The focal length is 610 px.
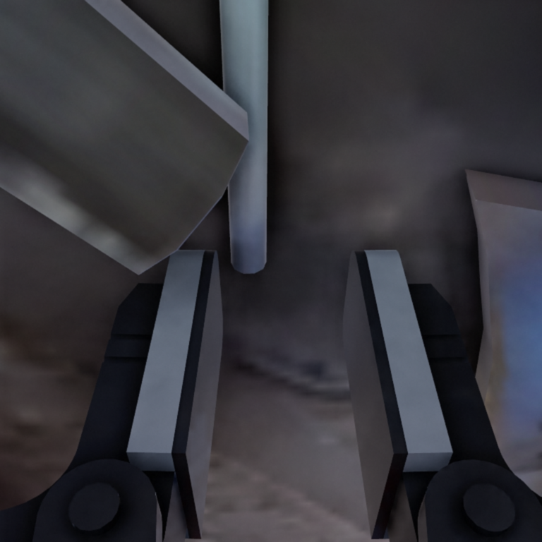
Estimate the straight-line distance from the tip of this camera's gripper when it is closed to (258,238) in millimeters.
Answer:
14

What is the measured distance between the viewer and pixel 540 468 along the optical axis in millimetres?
145

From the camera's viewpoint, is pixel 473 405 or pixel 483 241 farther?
pixel 483 241

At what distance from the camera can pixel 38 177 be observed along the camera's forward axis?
0.064m

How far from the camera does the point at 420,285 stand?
92mm

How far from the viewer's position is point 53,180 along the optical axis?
64 millimetres

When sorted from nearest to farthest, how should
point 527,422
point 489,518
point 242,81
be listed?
1. point 489,518
2. point 242,81
3. point 527,422

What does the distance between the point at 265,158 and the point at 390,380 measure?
0.122 ft

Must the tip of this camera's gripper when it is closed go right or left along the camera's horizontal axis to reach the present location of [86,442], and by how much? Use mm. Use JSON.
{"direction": "left", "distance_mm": 24}

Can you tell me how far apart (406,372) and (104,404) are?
0.038m

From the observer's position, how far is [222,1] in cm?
7.4

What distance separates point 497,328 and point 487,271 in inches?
0.57

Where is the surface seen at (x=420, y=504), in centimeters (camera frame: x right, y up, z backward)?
(1.7, -2.6, -6.7)

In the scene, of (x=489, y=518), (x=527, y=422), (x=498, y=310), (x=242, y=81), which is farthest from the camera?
(x=527, y=422)

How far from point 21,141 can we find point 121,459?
0.122 feet

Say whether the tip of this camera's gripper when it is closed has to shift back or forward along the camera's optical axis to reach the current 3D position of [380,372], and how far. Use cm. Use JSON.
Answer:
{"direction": "back", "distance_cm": 2.1}

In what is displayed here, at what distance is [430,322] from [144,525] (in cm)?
4.8

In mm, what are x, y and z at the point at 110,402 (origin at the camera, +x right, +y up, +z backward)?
(-20, -17, -77)

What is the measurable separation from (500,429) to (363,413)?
6.1 centimetres

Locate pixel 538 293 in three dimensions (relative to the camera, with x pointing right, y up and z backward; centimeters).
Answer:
(4.6, -0.4, -10.5)

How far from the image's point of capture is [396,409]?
7.1 cm

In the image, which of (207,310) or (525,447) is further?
(525,447)

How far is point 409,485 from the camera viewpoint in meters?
0.069

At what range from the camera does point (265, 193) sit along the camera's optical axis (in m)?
0.094

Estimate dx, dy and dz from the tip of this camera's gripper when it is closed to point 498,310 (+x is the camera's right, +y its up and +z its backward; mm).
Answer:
(38, 1, -11)

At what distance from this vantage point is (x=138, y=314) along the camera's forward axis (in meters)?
0.088

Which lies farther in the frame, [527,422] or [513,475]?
[527,422]
